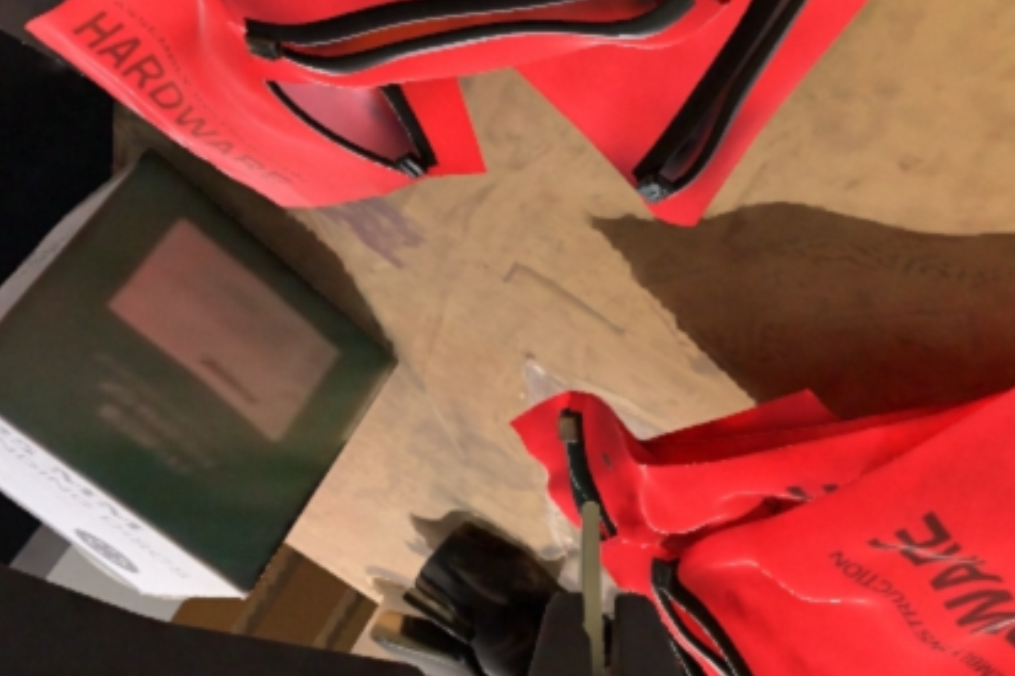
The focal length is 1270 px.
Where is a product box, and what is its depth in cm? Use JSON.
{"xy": [160, 424], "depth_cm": 54.9}
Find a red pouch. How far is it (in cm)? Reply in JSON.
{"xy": [713, 495], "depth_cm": 38.0}
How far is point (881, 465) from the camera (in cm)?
35.6
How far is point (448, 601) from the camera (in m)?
0.776
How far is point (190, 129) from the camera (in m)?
0.470
